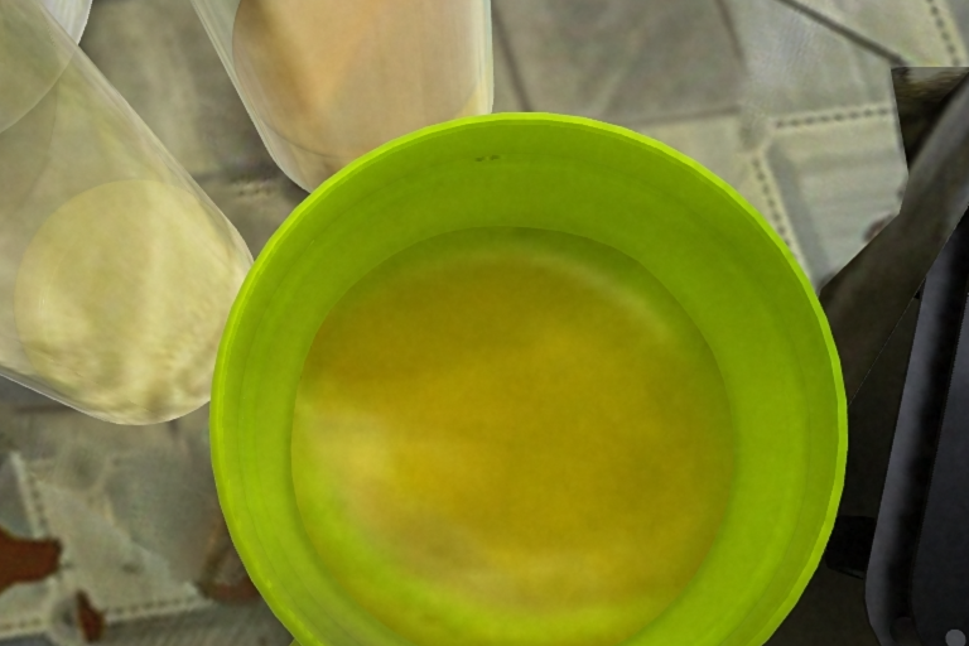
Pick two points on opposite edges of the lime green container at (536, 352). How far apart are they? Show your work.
Actual size ≈ 12.7 cm
Edges: (209, 427), (847, 427)
Apparent size = 847 − 209 = 638 px
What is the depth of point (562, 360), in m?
0.316
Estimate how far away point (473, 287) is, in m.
0.318
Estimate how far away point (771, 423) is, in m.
0.283
